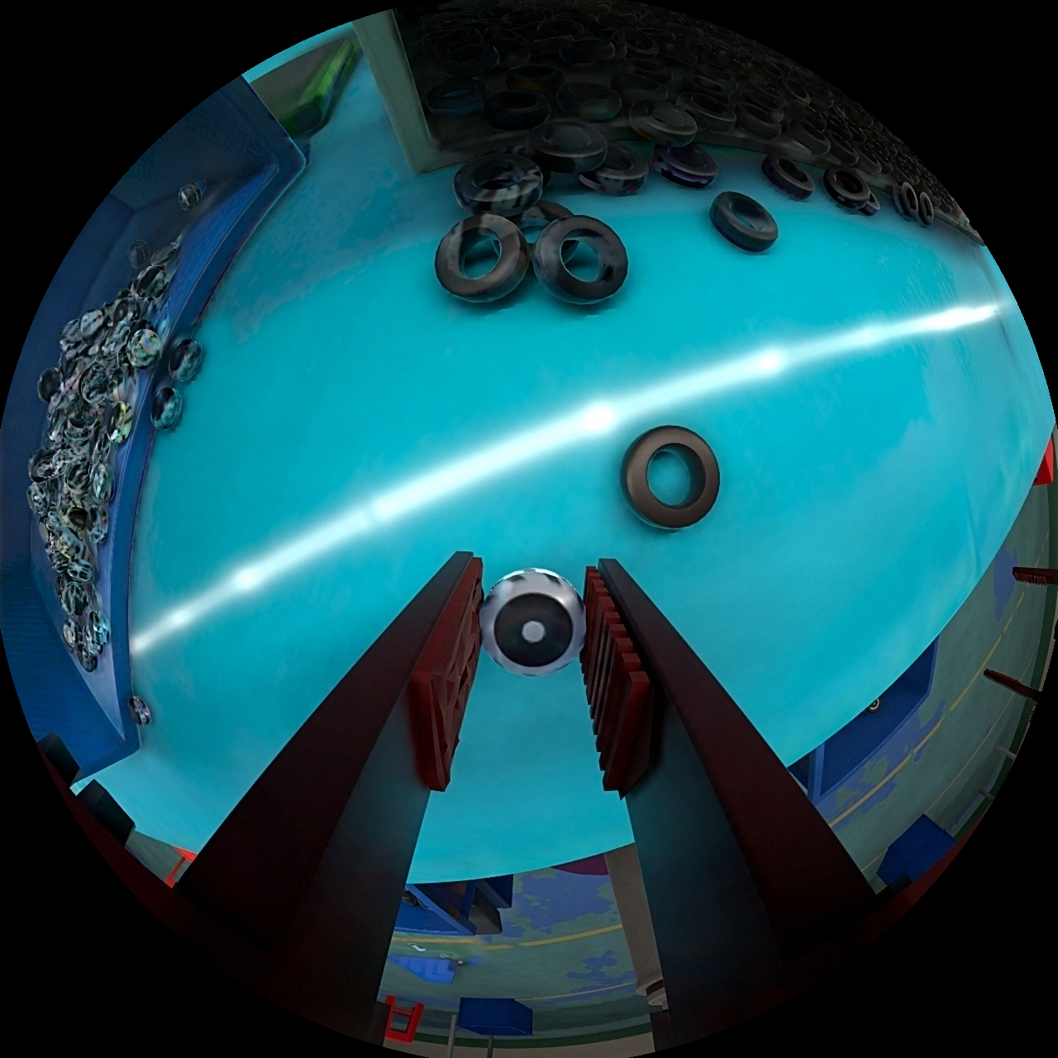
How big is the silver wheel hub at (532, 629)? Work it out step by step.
True size ≈ 2.3 cm
Edge pixels: (532, 568), (532, 676)
Size in the image = 676 - 568 = 108 px
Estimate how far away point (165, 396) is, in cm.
11.5
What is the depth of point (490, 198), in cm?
9.9
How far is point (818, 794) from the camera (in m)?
0.320
